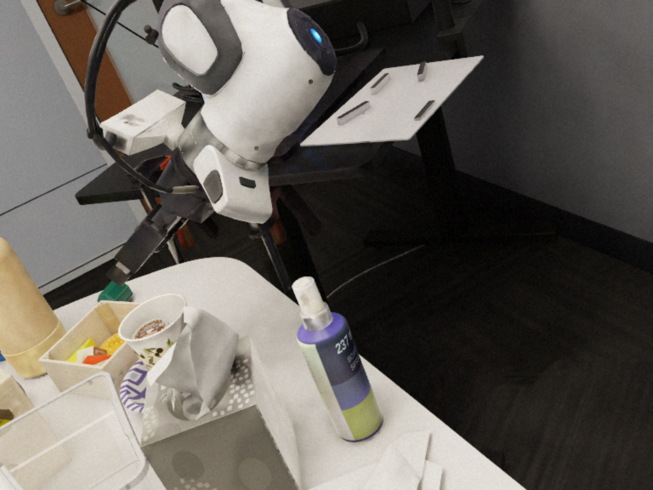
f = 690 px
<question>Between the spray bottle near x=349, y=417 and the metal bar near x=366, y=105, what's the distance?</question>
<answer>It's about 57.6 centimetres.</answer>
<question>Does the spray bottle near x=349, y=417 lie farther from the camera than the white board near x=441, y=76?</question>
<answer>No.</answer>
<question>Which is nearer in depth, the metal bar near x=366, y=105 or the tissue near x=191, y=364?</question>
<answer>It's the tissue.</answer>
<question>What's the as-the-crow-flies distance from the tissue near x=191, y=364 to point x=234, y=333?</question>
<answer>Looks like 6.0 centimetres.</answer>
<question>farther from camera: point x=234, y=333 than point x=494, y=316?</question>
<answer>No.</answer>
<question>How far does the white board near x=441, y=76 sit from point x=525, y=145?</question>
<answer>I'd say 100.7 centimetres.</answer>
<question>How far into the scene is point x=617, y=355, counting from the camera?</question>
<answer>164.3 centimetres from the camera.</answer>
